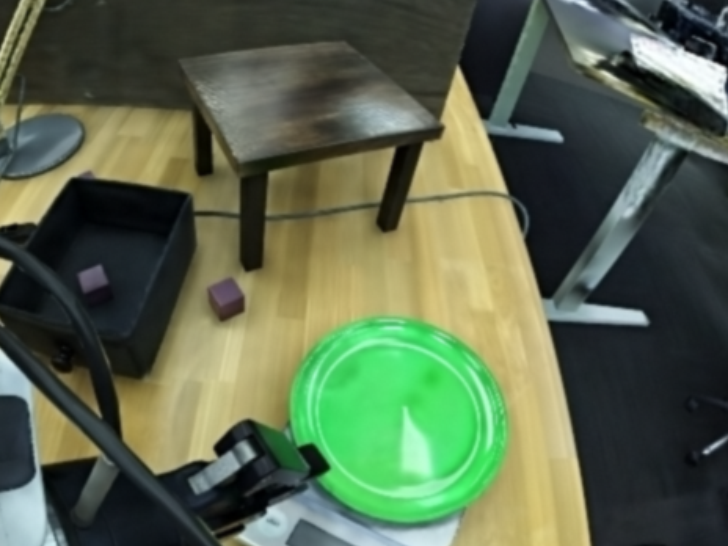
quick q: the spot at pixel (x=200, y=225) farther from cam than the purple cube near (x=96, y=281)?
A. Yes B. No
A.

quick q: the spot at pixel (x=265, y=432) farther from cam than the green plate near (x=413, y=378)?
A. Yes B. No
B.

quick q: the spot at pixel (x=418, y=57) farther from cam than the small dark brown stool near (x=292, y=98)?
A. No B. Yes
B.

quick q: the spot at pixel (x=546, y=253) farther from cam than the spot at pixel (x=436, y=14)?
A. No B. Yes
B.

